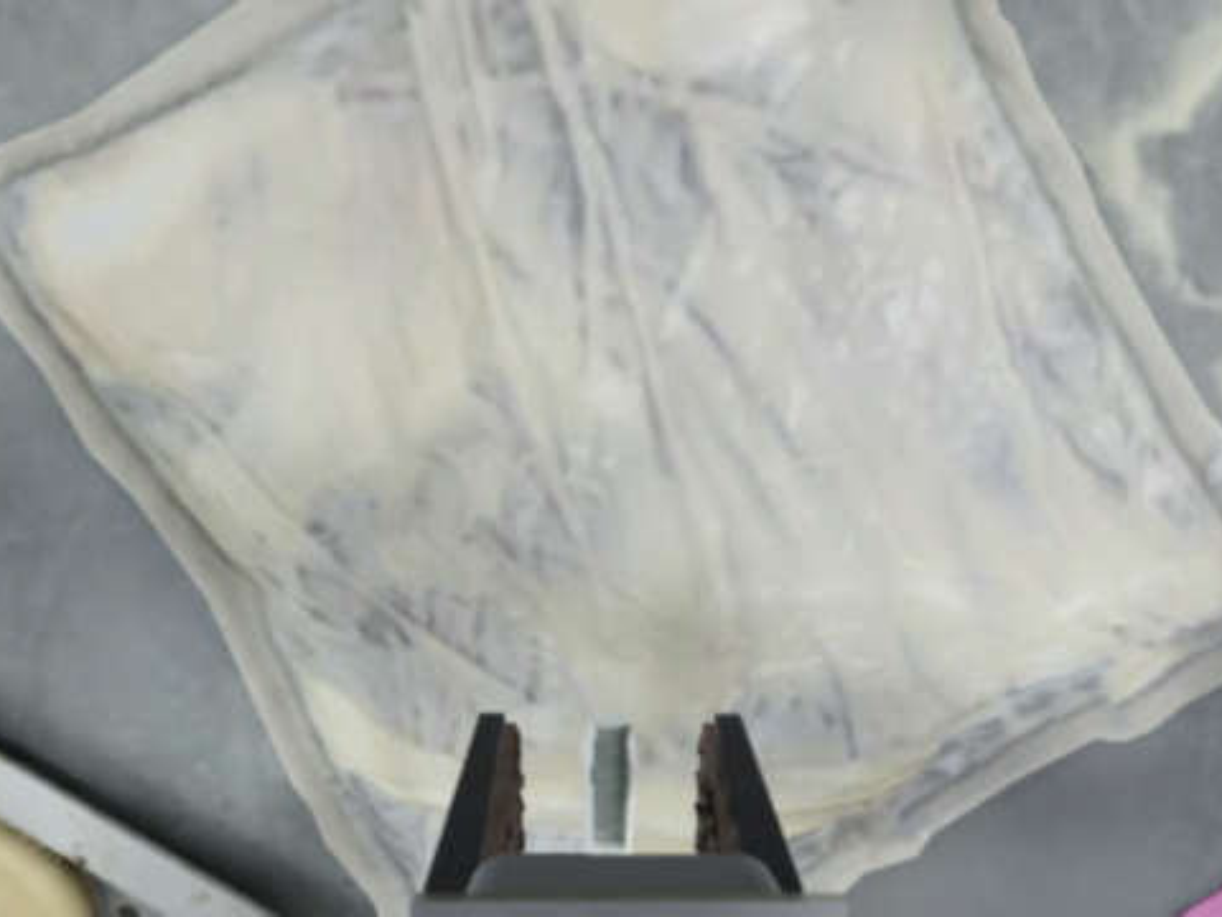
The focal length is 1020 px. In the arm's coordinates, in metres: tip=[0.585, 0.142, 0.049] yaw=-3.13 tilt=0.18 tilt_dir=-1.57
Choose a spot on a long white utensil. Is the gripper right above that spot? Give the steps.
Long white utensil: at (604, 780)
Where the gripper would land: (608, 754)
Offset right in the picture ≈ -0.001 m
Offset up in the picture ≈ -0.005 m
Picture right, in the arm's axes = (cos(yaw), sin(yaw)) = (cos(-3.13), sin(-3.13)) = (-1.000, -0.012)
Picture up, in the arm's axes = (-sin(yaw), cos(yaw)) = (0.012, -1.000)
Move = offset right × picture right + offset up × picture up = -0.001 × (-1.000, -0.012) + (-0.005) × (0.012, -1.000) = (0.001, 0.005) m
New position = tip + move = (0.585, 0.142) + (0.001, 0.005) = (0.586, 0.147) m
Distance to move = √(0.001² + 0.005²) = 0.005 m
Lined up (within 0.02 m)? 0.005 < 0.02, so yes
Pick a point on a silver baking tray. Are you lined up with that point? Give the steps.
Silver baking tray: at (141, 869)
Where the gripper would land: (608, 754)
Offset right in the picture ≈ -0.136 m
Offset up in the picture ≈ -0.082 m
Picture right, in the arm's axes = (cos(yaw), sin(yaw)) = (cos(-3.13), sin(-3.13)) = (-1.000, -0.012)
Picture up, in the arm's axes = (-sin(yaw), cos(yaw)) = (0.012, -1.000)
Move = offset right × picture right + offset up × picture up = -0.136 × (-1.000, -0.012) + (-0.082) × (0.012, -1.000) = (0.135, 0.084) m
New position = tip + move = (0.585, 0.142) + (0.135, 0.084) = (0.720, 0.226) m
Distance to move = √(0.135² + 0.084²) = 0.159 m
Lined up (within 0.02 m)? 0.159 ≥ 0.02, so no
